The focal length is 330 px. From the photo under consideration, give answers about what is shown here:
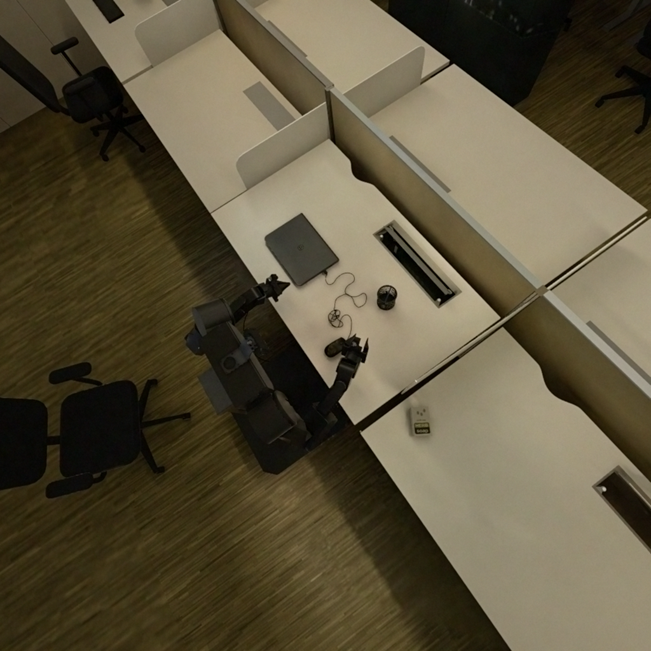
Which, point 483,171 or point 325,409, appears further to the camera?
point 483,171

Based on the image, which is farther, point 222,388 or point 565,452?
point 565,452

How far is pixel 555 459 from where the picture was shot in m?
1.293

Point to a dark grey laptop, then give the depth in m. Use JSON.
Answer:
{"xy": [287, 245], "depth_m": 1.666}

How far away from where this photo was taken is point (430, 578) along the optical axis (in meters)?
1.875

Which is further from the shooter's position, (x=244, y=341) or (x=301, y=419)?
(x=301, y=419)

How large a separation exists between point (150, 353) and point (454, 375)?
218.5cm

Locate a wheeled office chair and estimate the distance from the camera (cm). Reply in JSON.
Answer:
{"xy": [88, 449], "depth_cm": 186.4}

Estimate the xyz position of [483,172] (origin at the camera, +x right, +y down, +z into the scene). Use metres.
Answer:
(0.832, -0.805, 1.729)

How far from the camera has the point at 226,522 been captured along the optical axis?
2.089 metres

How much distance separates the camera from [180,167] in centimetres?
199.0

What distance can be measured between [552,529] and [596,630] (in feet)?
1.021

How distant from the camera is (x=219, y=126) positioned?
6.750ft

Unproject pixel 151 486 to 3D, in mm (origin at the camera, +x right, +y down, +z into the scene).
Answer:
(-1171, 1085, 2211)

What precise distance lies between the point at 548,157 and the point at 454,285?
2.981ft

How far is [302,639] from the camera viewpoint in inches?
73.21

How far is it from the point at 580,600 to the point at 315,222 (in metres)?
1.867

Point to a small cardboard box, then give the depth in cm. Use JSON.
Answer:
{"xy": [423, 425], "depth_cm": 134.8}

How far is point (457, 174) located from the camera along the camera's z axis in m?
1.744

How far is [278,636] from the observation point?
1.876 m
